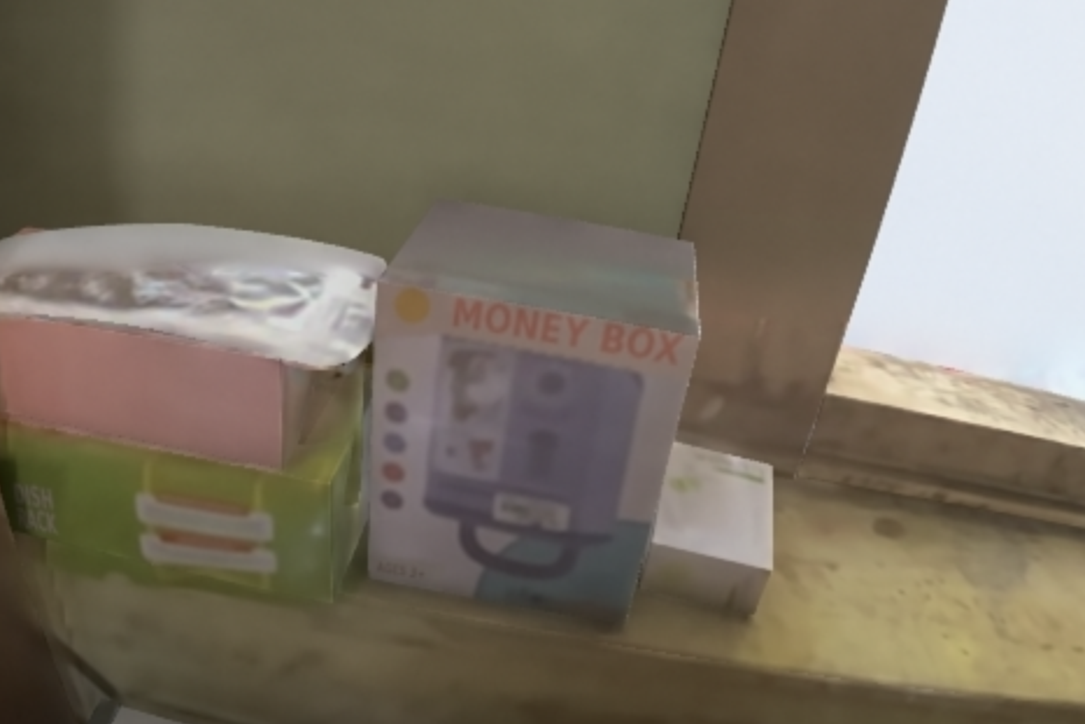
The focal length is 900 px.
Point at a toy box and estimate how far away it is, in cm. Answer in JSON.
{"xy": [515, 362], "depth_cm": 35.9}
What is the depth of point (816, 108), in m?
0.435
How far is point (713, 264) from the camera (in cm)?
49.1
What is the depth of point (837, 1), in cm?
40.1
